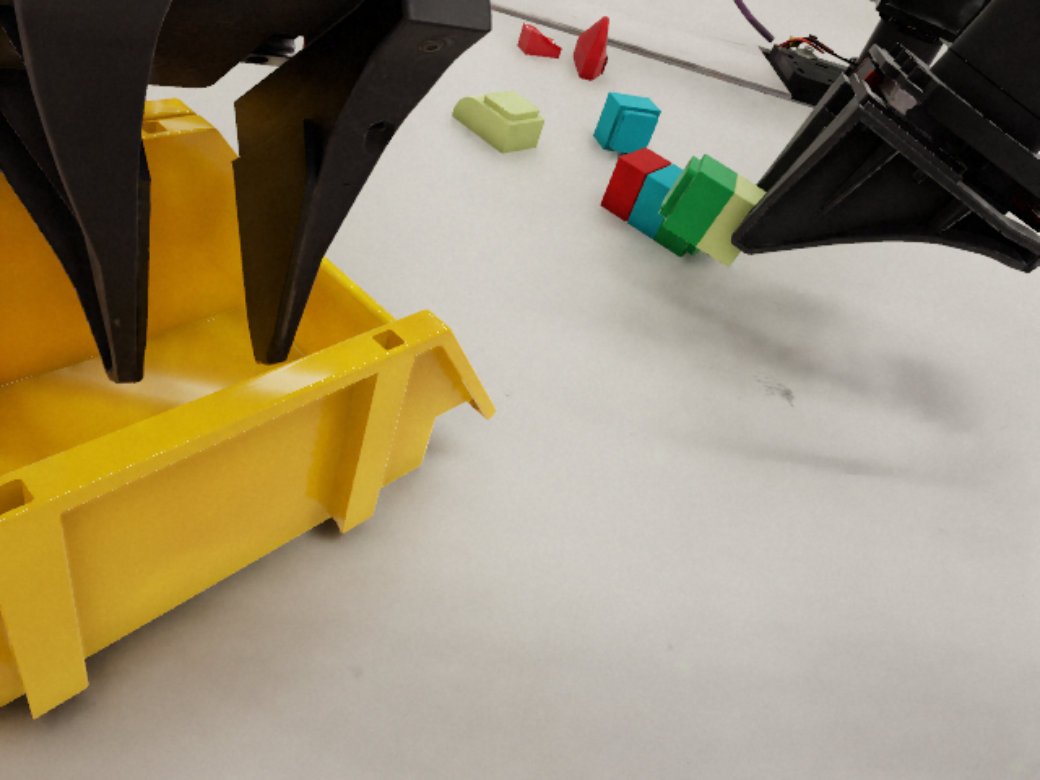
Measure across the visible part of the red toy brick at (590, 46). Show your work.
Real size ~ 4.4 cm
Edges: (589, 80), (592, 26)
Size in the image = sqrt((592 - 589)**2 + (80 - 26)**2) = 54 px
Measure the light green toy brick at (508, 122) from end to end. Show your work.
Real size ~ 4.9 cm
Edges: (473, 95), (537, 144)
Size in the image = sqrt((537 - 473)**2 + (144 - 95)**2) = 81 px
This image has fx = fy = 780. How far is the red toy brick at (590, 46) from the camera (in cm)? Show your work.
Depth = focal length * real size / size in the image = 780 * 4.4 / 54 = 63.6 cm
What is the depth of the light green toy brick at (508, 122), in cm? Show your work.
Depth = focal length * real size / size in the image = 780 * 4.9 / 81 = 47.2 cm
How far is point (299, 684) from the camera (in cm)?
20.8
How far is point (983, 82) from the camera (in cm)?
30.5
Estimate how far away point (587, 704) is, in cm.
22.8
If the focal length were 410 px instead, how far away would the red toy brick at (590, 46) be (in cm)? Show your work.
Depth = focal length * real size / size in the image = 410 * 4.4 / 54 = 33.4 cm
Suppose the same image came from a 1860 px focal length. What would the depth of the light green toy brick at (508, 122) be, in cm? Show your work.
Depth = focal length * real size / size in the image = 1860 * 4.9 / 81 = 112.5 cm
